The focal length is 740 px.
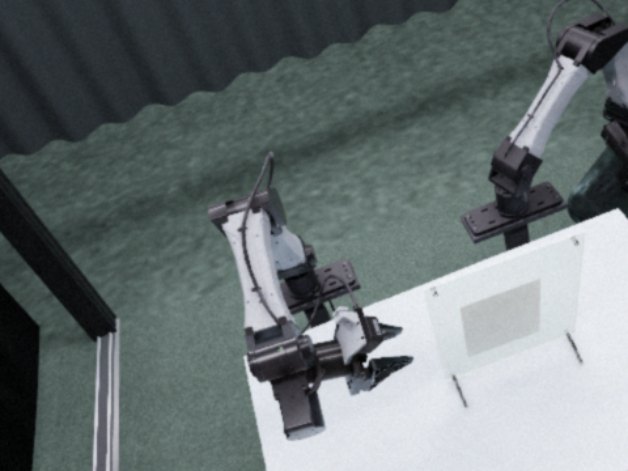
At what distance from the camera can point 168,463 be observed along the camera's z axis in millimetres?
2102

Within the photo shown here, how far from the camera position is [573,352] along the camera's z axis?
48.61 inches

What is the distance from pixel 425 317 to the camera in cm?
138.3

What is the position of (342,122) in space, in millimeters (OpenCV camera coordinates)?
(121, -459, 2986)

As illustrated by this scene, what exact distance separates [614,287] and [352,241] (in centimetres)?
126.6

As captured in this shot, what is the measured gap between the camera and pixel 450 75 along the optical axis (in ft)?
9.87

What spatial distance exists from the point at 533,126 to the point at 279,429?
73.6 cm

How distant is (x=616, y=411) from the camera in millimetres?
1139

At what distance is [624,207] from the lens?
1677mm

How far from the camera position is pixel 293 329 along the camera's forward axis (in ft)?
3.37

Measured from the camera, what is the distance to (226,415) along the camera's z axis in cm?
215.4

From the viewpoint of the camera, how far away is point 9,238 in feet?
7.16

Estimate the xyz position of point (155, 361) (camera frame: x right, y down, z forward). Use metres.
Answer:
(-0.481, 0.389, 2.378)

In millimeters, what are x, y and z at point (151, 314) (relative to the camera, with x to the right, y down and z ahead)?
(-525, 259, 2529)
